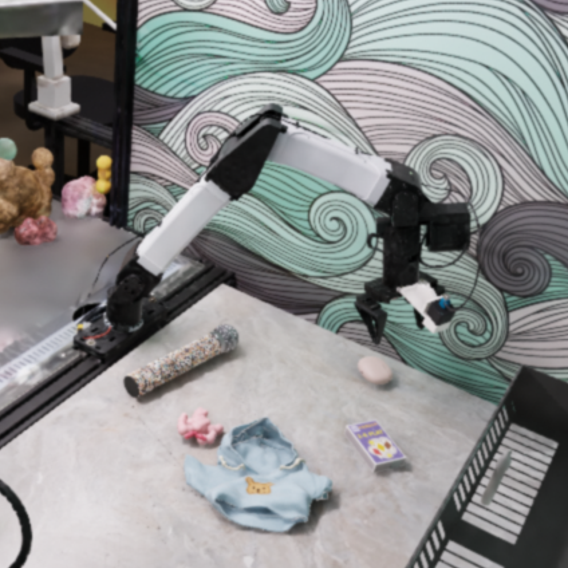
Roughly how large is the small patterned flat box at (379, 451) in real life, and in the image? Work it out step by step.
Actual size ≈ 9.1 cm
Opposite edges: (358, 423), (392, 468)
Size in pixels = √((392 − 358)² + (468 − 423)²) = 56 px
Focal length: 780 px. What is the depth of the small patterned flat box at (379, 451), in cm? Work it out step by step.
Depth = focal length × actual size ÷ size in pixels = 780 × 9.1 ÷ 56 = 126.8 cm
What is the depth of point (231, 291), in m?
1.548
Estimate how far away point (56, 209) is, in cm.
174.2
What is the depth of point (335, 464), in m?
1.188
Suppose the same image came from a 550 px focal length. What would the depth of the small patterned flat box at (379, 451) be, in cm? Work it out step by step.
Depth = focal length × actual size ÷ size in pixels = 550 × 9.1 ÷ 56 = 89.4 cm
